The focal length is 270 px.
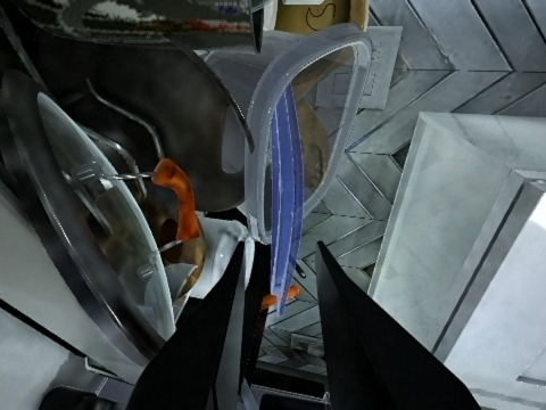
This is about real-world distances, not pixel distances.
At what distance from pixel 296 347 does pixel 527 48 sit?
0.876 meters

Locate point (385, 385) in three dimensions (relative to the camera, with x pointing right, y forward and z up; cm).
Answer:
(2.8, 6.9, -4.6)

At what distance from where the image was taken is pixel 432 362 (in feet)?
0.244

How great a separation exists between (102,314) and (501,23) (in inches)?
23.52

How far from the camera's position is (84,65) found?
152mm

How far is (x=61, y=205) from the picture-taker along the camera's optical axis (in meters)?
0.068

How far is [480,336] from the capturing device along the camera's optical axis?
0.935ft

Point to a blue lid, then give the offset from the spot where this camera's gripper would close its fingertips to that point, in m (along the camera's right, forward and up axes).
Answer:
[288, 208], offset (0.002, -0.025, 0.021)

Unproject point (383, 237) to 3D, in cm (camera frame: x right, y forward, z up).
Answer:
(25.1, 61.8, -7.5)

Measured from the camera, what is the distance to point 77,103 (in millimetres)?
168

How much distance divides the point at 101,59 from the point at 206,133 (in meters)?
0.072

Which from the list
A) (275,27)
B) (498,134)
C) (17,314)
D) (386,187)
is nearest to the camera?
(17,314)

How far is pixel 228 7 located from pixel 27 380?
295 millimetres

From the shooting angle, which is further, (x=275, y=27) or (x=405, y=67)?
(x=405, y=67)

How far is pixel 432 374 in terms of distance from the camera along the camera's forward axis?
0.071 meters

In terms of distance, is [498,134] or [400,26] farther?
[400,26]

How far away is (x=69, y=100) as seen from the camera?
15.7cm

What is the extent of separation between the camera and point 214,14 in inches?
3.81

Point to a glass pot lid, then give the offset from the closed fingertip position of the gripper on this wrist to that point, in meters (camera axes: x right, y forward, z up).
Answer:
(80, 179), offset (-0.066, -0.051, 0.031)
